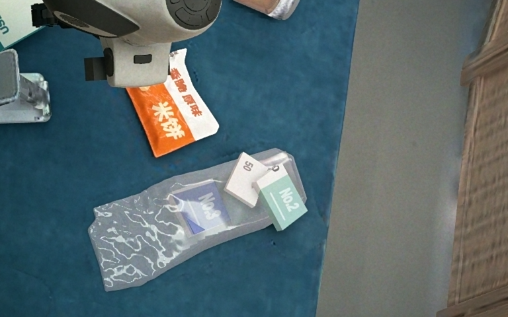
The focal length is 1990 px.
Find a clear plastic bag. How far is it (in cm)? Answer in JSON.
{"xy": [129, 236], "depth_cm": 248.5}
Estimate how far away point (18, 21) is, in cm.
249.0
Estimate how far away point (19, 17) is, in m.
2.491
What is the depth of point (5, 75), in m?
2.389
